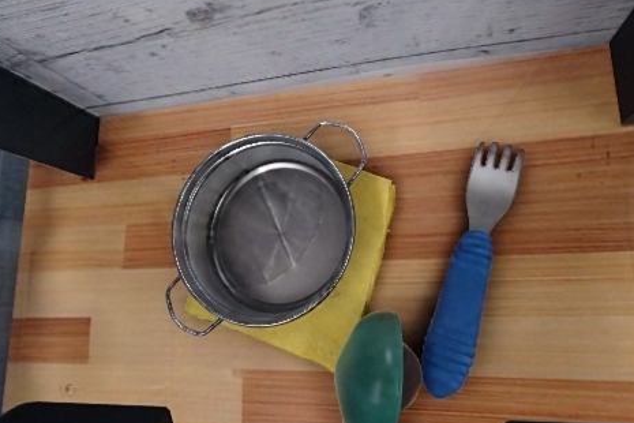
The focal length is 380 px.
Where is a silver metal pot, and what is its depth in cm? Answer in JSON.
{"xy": [246, 242], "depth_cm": 22.5}
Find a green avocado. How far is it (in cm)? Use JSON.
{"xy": [372, 399], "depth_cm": 15.4}
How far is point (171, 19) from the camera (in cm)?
18.1
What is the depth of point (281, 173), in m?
0.226
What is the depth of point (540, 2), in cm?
17.7
